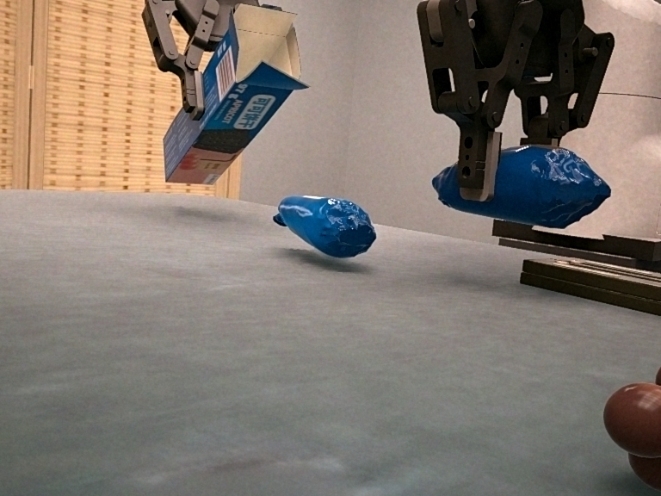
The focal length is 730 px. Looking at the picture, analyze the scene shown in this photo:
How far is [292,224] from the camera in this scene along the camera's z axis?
48.3 centimetres

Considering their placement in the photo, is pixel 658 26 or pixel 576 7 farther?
pixel 658 26

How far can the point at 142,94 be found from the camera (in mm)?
1649

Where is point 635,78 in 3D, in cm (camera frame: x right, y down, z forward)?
(29.2, -16.2, 70.0)

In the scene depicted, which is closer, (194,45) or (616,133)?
(194,45)

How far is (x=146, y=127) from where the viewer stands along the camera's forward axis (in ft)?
5.48

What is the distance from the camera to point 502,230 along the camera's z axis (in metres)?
0.78

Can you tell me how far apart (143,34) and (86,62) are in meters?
0.15

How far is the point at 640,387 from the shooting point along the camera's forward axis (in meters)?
0.16

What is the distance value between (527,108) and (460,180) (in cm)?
6.7

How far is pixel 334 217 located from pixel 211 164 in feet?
0.94

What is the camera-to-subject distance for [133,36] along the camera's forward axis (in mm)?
1613

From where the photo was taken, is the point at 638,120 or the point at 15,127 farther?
the point at 15,127

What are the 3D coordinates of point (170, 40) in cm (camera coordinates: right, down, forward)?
(-13.5, -17.5, 61.7)

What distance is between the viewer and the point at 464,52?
0.37 m

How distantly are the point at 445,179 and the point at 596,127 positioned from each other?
0.35 metres

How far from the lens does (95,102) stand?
1.57 m
